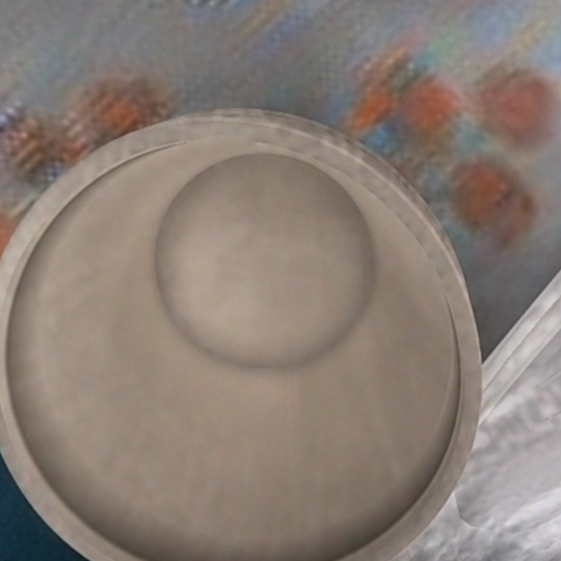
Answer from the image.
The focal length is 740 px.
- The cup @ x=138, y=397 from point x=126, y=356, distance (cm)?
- 1 centimetre
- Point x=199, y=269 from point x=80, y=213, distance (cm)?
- 7 centimetres
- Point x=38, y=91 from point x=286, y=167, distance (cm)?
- 7 centimetres
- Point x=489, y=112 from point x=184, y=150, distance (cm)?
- 10 centimetres
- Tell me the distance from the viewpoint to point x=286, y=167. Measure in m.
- 0.18 metres
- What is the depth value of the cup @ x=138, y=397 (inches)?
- 6 inches
